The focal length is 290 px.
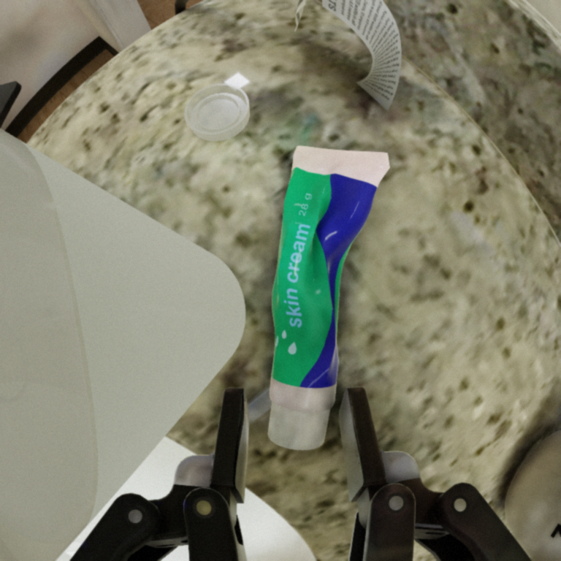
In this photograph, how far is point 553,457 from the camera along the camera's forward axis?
0.085 m

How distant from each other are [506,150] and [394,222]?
8.9 centimetres

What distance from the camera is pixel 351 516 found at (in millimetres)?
114

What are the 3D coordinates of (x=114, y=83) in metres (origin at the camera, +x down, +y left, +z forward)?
(-0.121, 0.102, 0.128)

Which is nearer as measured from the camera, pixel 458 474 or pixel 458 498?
pixel 458 498

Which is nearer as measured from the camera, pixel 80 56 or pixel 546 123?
pixel 546 123

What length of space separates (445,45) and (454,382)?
0.561 feet

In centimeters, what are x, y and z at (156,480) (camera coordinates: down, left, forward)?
(22.5, 14.0, 25.1)

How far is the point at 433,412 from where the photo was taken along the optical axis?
0.381 ft

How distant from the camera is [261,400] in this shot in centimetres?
11.8

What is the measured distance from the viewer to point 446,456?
11.5cm

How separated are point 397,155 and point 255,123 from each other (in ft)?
0.231

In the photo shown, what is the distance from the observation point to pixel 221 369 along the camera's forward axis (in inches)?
4.68

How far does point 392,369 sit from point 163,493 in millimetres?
308

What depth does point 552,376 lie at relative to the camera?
0.115 metres

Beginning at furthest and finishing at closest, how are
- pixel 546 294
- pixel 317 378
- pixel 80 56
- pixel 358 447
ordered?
1. pixel 80 56
2. pixel 546 294
3. pixel 317 378
4. pixel 358 447

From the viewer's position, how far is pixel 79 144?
0.414 ft

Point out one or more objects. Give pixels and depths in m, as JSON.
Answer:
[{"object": "green tube", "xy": [321, 223], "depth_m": 0.102}]
